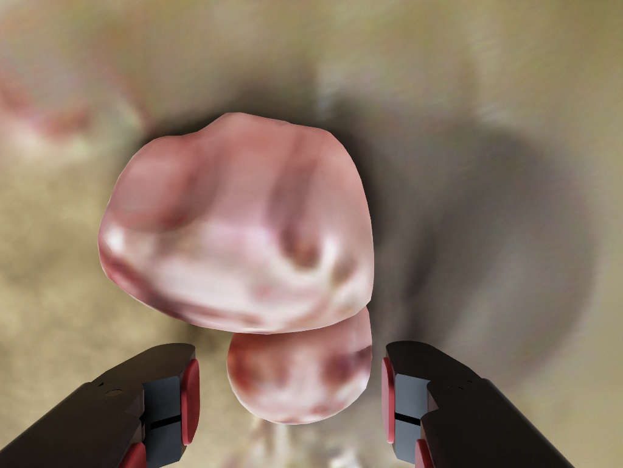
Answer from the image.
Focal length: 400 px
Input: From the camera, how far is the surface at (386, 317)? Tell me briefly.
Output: It's 227 mm away.
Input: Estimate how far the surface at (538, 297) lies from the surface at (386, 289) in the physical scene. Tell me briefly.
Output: approx 86 mm
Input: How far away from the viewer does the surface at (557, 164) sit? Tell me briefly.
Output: Somewhere near 211 mm.
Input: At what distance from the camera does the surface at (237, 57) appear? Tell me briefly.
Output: I'd say 202 mm.
